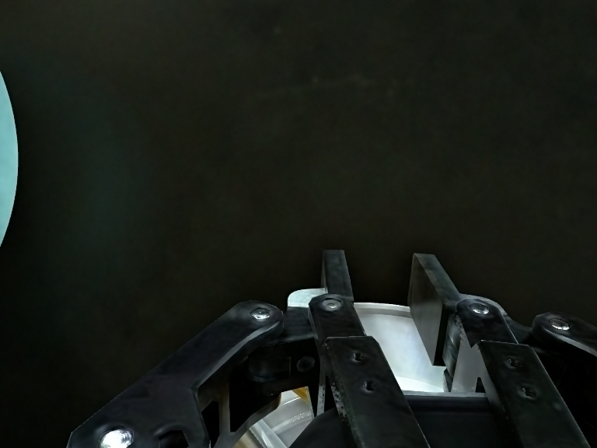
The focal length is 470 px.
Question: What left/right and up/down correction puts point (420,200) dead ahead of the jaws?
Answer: 18 mm right, then 24 mm up

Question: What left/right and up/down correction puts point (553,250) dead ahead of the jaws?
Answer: 67 mm right, then 7 mm up

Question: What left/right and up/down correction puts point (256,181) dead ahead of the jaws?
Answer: 44 mm left, then 31 mm up

